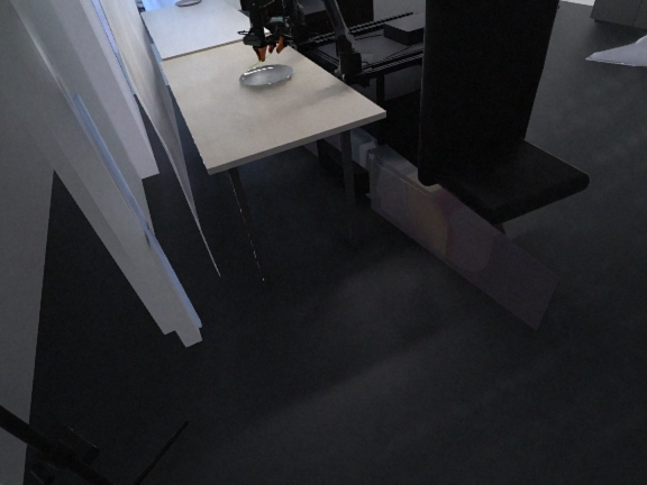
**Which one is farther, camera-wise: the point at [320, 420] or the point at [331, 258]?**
the point at [331, 258]

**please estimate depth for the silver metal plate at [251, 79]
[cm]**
193 cm

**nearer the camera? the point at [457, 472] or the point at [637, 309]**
the point at [457, 472]

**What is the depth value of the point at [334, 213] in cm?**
229 cm

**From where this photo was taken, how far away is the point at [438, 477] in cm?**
126 cm

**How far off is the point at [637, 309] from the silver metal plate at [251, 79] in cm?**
197 cm

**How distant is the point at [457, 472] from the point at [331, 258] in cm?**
107 cm

